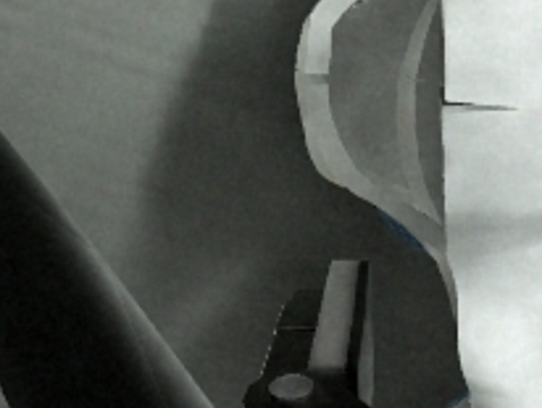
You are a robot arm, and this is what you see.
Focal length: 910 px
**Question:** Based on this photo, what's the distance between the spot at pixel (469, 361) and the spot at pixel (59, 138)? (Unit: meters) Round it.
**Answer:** Somewhere around 0.07 meters.

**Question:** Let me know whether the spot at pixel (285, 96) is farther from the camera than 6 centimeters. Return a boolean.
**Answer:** true

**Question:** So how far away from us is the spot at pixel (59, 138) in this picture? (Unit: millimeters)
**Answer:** I'd estimate 148 millimeters.

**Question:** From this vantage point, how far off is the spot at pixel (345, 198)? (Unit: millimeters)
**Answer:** It's roughly 166 millimeters from the lens.

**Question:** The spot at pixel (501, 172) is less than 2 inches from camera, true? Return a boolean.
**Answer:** false

